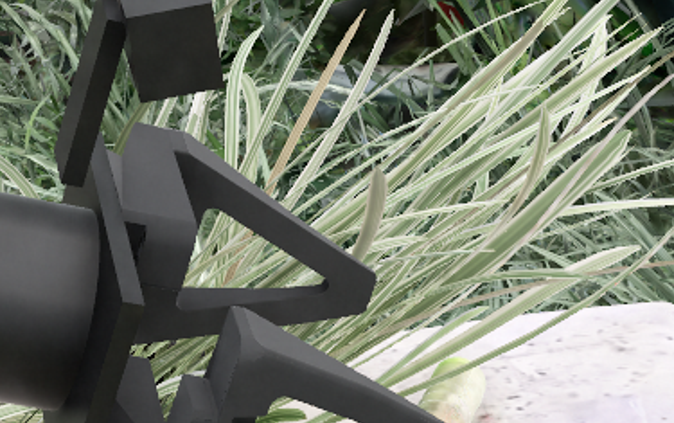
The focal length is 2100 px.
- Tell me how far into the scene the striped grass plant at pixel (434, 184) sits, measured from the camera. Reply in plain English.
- About 95.5 cm from the camera.
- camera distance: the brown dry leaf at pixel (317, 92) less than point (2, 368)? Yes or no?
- No
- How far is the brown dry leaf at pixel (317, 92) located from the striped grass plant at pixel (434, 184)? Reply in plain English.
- ~14.1 cm
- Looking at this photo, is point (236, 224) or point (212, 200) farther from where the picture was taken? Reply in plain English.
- It would be point (236, 224).
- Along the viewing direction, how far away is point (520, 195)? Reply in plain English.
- It's 71.8 cm away.
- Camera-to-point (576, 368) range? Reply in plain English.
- Depth: 138.6 cm.
